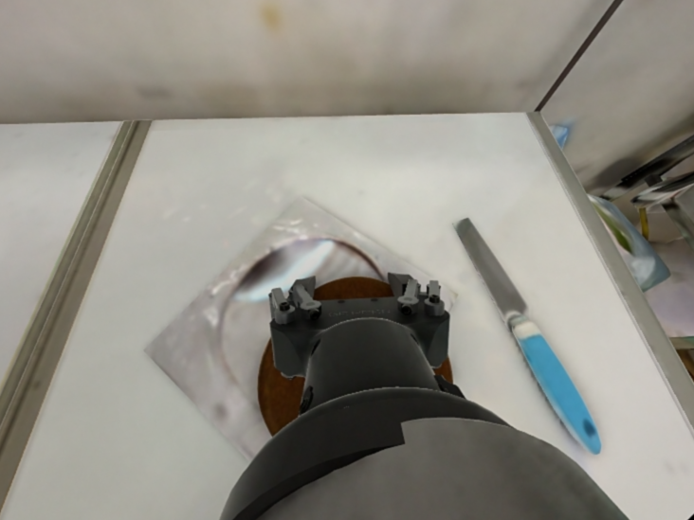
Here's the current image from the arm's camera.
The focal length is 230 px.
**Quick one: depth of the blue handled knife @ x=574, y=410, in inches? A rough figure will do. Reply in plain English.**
The distance between the lens and the blue handled knife @ x=574, y=410 is 8 in.

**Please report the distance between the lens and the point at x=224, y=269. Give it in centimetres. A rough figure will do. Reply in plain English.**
From where the picture was taken, the point at x=224, y=269 is about 25 cm away.

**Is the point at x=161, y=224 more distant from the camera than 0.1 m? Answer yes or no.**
yes

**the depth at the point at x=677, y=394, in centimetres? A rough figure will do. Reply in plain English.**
The point at x=677, y=394 appears at a camera distance of 20 cm.

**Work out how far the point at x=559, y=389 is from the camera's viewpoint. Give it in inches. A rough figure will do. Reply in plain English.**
From the lens, the point at x=559, y=389 is about 8 in away.

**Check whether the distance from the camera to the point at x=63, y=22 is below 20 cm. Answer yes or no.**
no

